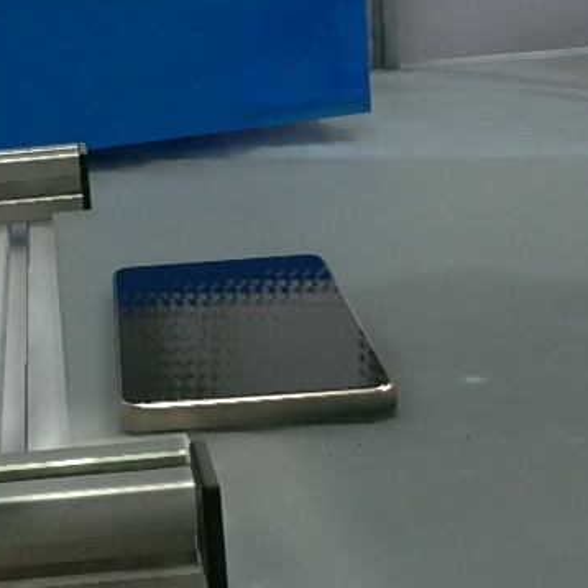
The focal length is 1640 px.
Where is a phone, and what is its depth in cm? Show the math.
Pixel: (309, 352)
Edge pixels: (115, 350), (366, 333)
Size in pixels = sqrt((366 - 115)**2 + (350 - 333)**2) = 252 px
Real size ~ 7.6 cm
Distance from the camera = focal length * real size / size in pixels = 1640 * 7.6 / 252 = 49.5 cm
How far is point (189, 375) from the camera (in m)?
0.467
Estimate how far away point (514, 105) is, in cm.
93.4
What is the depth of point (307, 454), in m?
0.424
